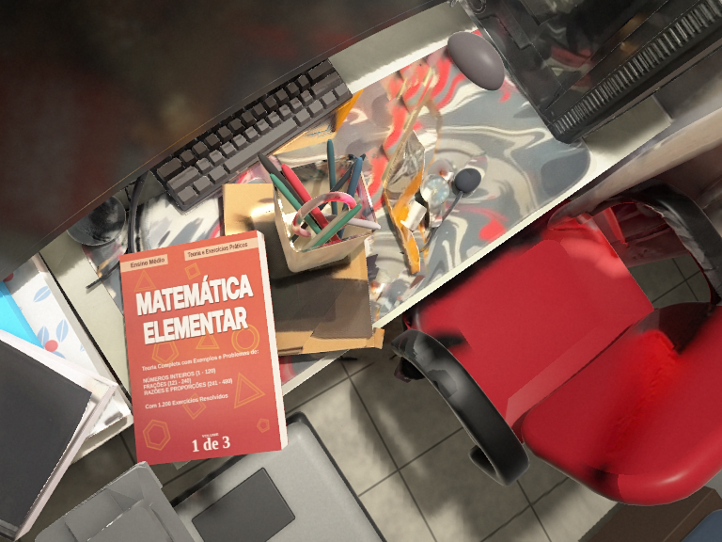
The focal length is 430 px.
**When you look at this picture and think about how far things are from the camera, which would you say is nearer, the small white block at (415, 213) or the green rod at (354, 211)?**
green rod

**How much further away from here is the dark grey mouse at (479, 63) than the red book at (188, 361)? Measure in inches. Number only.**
6.1

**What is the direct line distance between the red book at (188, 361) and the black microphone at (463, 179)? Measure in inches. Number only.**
17.1

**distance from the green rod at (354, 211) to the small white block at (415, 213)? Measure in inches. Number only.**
5.9

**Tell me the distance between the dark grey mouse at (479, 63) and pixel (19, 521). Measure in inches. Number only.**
30.6

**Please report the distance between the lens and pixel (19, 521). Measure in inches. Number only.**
15.4

